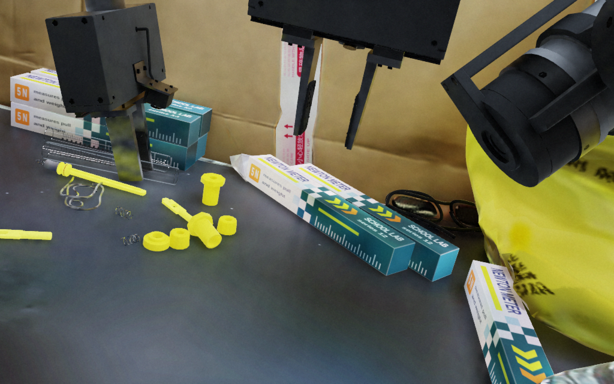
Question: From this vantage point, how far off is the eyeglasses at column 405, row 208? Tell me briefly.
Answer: About 676 millimetres.

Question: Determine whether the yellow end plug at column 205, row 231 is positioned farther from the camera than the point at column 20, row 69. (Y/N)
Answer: N

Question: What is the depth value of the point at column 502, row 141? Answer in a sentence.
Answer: It's roughly 336 millimetres from the lens.

